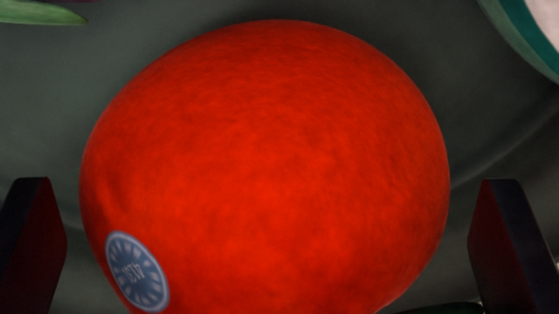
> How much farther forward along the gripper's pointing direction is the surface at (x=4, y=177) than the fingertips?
Around 4.0 cm to go.
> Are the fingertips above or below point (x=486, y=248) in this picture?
The fingertips appear above point (x=486, y=248) in the picture.
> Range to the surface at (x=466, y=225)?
That's 19.2 cm.
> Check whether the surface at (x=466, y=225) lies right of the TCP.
Yes.
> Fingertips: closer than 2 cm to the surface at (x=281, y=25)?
No.
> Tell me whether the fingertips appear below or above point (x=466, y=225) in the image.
The fingertips appear above point (x=466, y=225) in the image.
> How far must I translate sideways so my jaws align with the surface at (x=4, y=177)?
Looks like 8.0 cm left.
